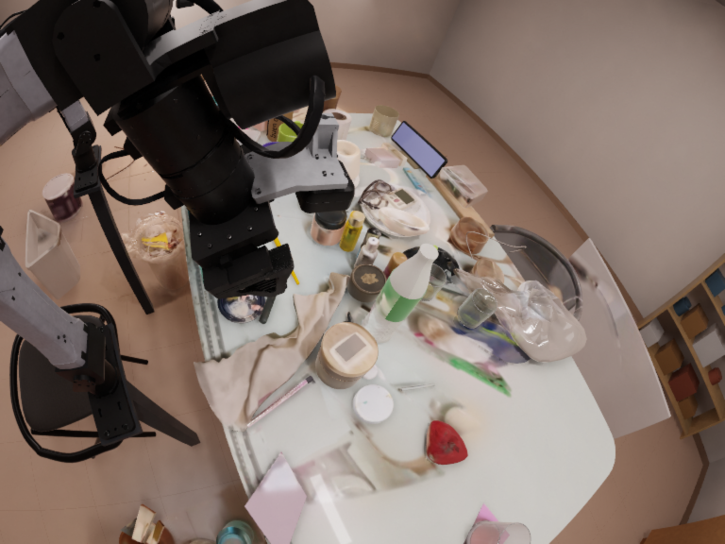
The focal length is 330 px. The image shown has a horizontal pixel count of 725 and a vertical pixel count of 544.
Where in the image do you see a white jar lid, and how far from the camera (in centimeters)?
[375, 409], 52.3 centimeters

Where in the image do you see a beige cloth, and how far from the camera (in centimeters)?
(280, 359), 53.5 centimeters

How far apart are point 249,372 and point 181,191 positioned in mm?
392

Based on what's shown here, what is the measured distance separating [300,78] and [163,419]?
32.69 inches

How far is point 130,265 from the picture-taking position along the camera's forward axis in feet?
3.32

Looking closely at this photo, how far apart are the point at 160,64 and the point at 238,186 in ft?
0.34

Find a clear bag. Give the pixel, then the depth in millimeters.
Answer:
(530, 310), 704 millimeters

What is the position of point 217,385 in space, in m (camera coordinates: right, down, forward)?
(-0.239, 0.187, 0.489)

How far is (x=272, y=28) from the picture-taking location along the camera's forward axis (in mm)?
128

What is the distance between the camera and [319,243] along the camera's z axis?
71.4cm

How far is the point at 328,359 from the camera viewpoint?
477 mm

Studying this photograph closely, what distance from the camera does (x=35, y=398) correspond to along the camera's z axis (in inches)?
20.90

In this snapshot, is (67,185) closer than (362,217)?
No

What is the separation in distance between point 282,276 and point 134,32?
7.59 inches

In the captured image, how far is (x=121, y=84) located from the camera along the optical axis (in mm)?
105

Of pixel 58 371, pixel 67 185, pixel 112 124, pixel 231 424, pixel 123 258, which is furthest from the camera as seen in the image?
pixel 67 185

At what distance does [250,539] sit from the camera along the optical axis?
0.76 meters

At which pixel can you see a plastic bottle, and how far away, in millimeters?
[385,321], 539 millimeters

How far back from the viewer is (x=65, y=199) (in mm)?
1290

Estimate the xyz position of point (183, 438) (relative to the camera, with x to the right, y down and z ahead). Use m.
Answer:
(-0.585, 0.545, 0.880)

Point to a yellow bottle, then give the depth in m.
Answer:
(347,246), 0.714 m
